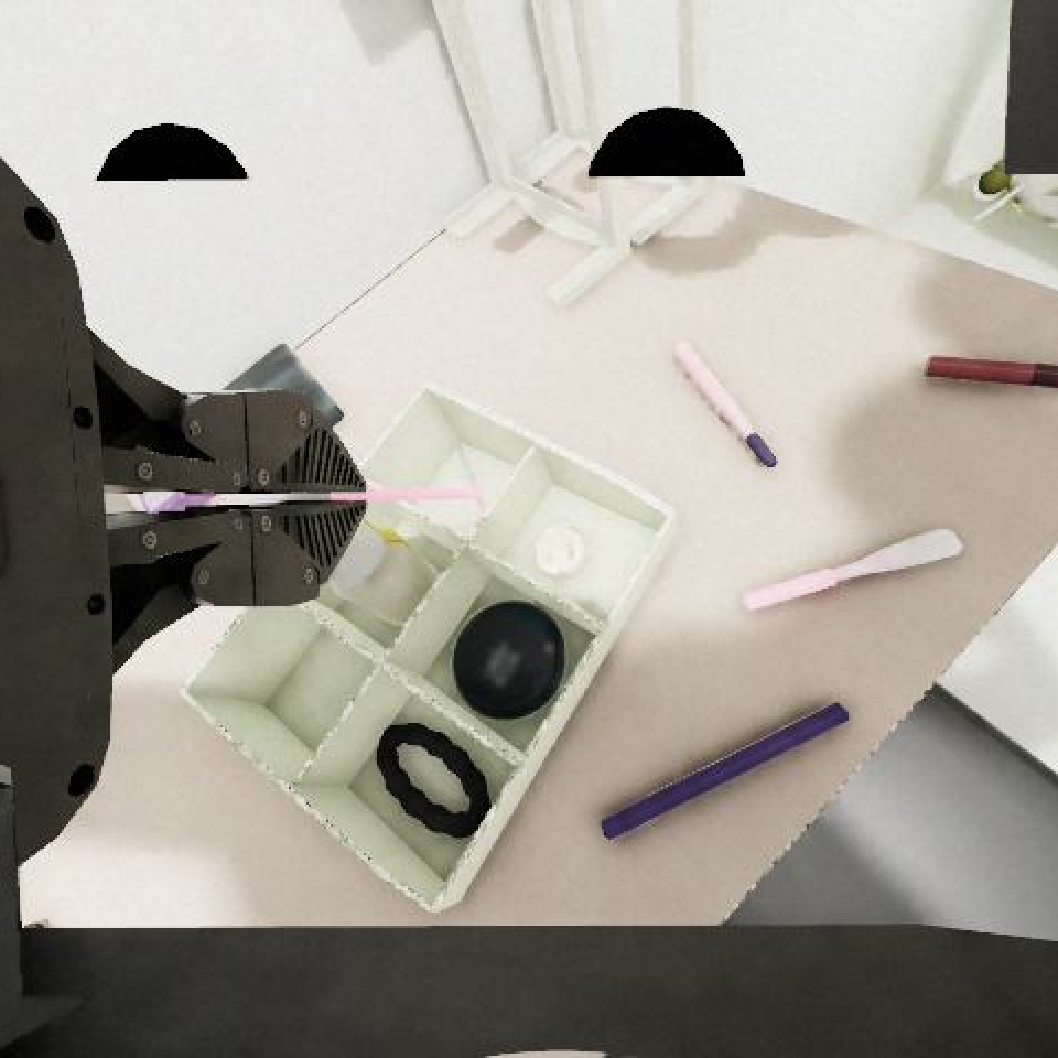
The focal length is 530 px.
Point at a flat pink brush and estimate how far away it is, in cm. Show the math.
Position in the image: (935, 543)
Edges: (743, 600), (958, 538)
Apparent span = sqrt((958 - 743)^2 + (600 - 538)^2) = 224 px
Actual span ≈ 11.0 cm
Distance = focal length * actual span / apparent span = 530 * 11.0 / 224 = 26.0 cm
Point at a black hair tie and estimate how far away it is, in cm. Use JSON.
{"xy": [474, 814], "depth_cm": 25.9}
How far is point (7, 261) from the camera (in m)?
0.059
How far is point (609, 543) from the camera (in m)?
0.315
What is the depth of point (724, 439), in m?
0.328
